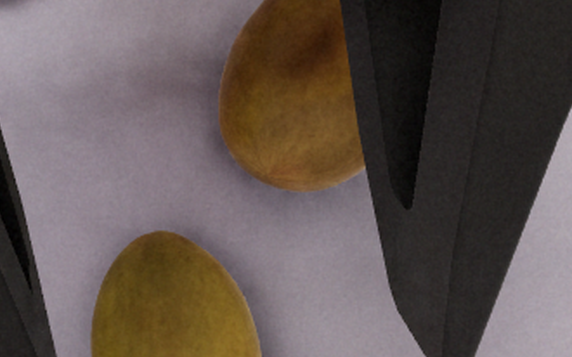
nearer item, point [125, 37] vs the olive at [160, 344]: The olive at [160, 344]
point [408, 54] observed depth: 11.0 centimetres
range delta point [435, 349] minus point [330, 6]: -6.1 centimetres
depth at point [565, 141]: 19.0 centimetres
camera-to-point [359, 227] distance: 18.1 centimetres
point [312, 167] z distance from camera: 16.7 centimetres
